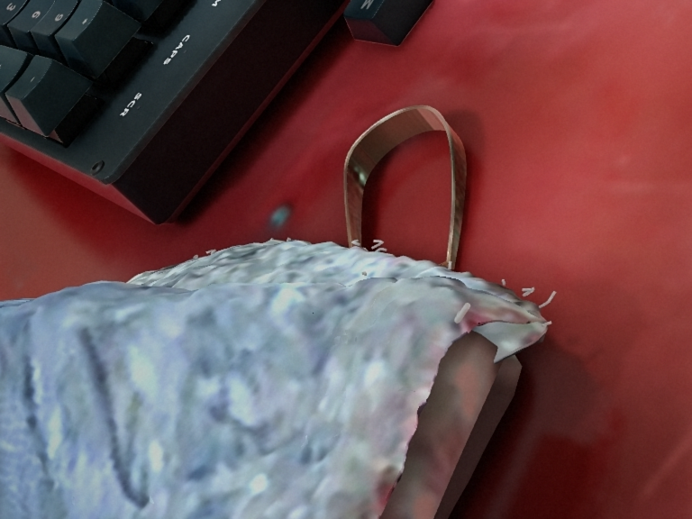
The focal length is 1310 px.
Prompt: Along the viewing direction, how far away is the curved metallic band at (371, 148) in cm? Roughly is fine.
Response: 29 centimeters

Prompt: Along the viewing direction, how far away is the spot at pixel (455, 201) in cm? Roughly is fine.
Response: 26 centimeters

Prompt: Along the viewing direction, how far away is the spot at pixel (382, 433) in cm? Roughly is fine.
Response: 20 centimeters

Prompt: Along the viewing direction, how far away is the spot at pixel (125, 251) in cm? Roughly is fine.
Response: 33 centimeters

Prompt: Along the viewing direction, how far away is the spot at pixel (420, 366) in cm? Roughly is fine.
Response: 20 centimeters

Prompt: Along the viewing direction, how far away is the spot at pixel (226, 278) in cm? Roughly is fine.
Response: 26 centimeters

Prompt: Taking depth into account, what's the distance between the spot at pixel (125, 251) and the curved metallic band at (371, 148) in cm? Roughly is fine.
Response: 8 centimeters

